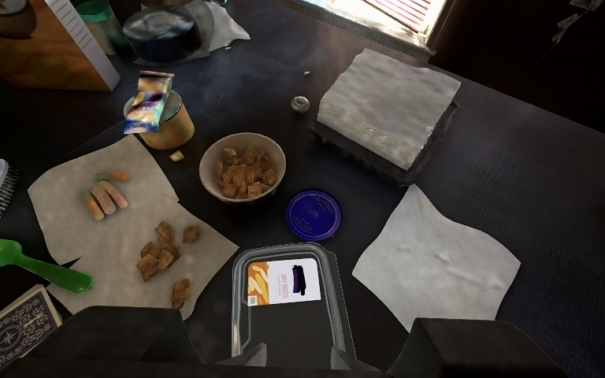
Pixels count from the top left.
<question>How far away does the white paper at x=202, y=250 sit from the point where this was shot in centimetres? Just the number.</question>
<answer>32.1</answer>
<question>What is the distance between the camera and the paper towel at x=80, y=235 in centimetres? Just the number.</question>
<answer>32.6</answer>
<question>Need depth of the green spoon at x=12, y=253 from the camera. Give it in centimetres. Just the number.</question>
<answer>31.0</answer>
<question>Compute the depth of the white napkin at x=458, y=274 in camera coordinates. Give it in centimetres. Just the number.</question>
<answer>31.8</answer>
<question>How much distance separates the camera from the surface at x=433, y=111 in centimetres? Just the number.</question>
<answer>35.6</answer>
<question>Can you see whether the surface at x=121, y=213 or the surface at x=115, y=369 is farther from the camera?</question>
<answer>surface at x=121, y=213</answer>
